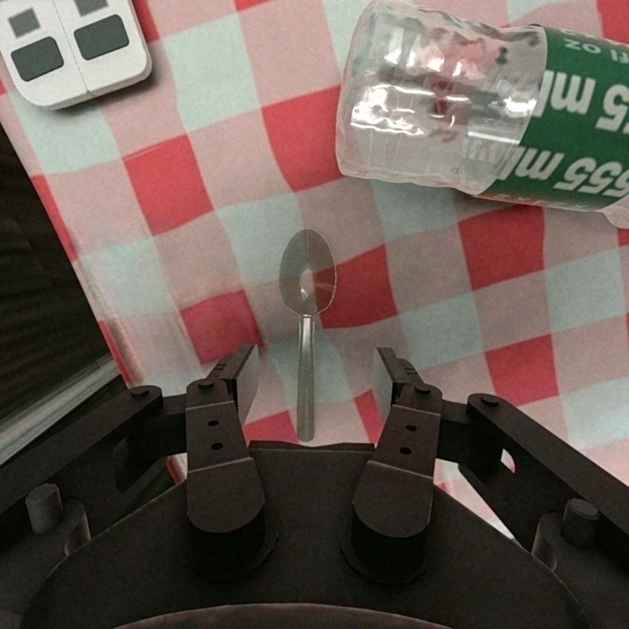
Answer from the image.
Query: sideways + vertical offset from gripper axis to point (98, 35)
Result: It's 9.1 cm left and 13.7 cm up in the gripper's frame.
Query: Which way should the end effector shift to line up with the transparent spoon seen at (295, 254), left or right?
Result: Pretty sure it's left.
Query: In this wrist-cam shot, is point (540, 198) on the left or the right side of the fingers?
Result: Pretty sure it's right.
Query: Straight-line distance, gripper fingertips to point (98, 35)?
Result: My estimate: 16.7 cm.
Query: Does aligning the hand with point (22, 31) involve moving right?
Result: nope
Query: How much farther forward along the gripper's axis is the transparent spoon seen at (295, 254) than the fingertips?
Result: 4.4 cm from the fingertips.
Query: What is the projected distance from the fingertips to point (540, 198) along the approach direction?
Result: Point (540, 198): 0.9 cm.
